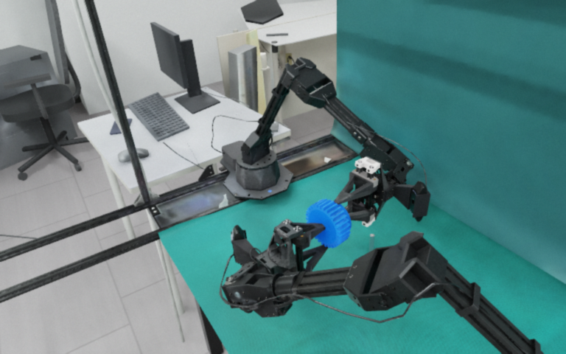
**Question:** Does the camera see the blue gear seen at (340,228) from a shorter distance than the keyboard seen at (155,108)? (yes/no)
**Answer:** yes

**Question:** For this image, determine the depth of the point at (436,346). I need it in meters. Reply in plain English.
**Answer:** About 0.84 metres from the camera.

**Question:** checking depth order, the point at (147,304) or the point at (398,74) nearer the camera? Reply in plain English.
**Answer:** The point at (398,74) is nearer.

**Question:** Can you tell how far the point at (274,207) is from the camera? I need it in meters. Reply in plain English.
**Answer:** About 1.27 metres.

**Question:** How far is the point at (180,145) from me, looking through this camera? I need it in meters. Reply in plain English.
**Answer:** Maybe 1.68 metres.

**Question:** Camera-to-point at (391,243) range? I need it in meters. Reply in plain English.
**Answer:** Looks like 1.10 metres.

